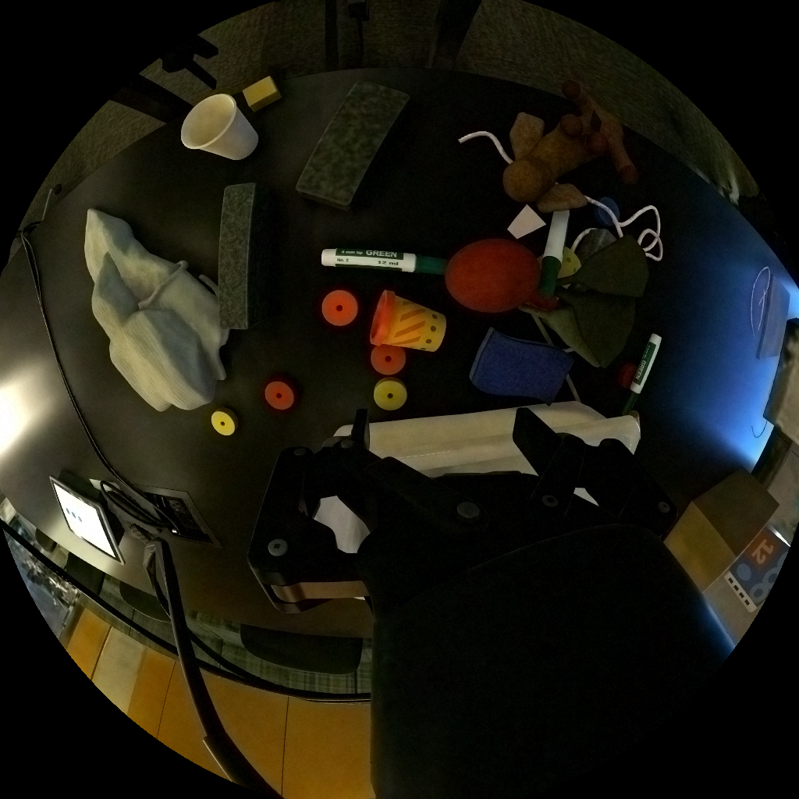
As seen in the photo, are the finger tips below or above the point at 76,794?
The finger tips appear above the point at 76,794 in the photo.
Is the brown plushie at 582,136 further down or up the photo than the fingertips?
In the photo, the brown plushie at 582,136 appears further up.
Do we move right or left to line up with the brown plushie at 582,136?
Right for the brown plushie at 582,136.
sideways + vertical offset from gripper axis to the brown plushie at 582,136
Shift 0.141 m right and 0.241 m up.
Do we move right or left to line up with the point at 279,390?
Left for the point at 279,390.
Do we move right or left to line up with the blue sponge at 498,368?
Right for the blue sponge at 498,368.
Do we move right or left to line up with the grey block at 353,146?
Left for the grey block at 353,146.
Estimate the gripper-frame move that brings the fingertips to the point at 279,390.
It's 0.150 m left, 0.024 m down and 0.122 m forward.
